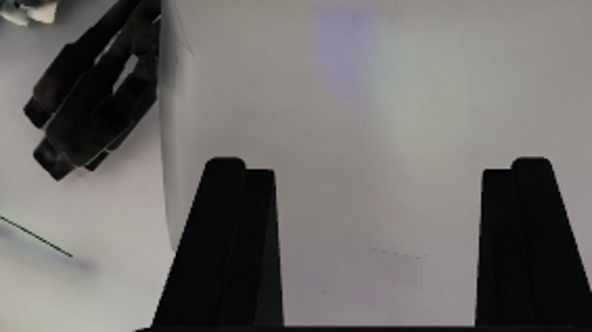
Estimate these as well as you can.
Give the depth of point (377,76) relative to the camera.
[a] 3.7in
[b] 7.3in
[b]
Which sits closer to the camera, point (197,7) or point (590,230), in this frame?
[a] point (197,7)
[b] point (590,230)
[a]
Distance between point (335,44) and point (582,28) please
[a] 1.4in
[b] 0.7in
[a]
What's the depth of point (306,78) in this frame?
[a] 15.6in
[b] 7.4in
[c] 10.7in
[d] 5.1in
[b]
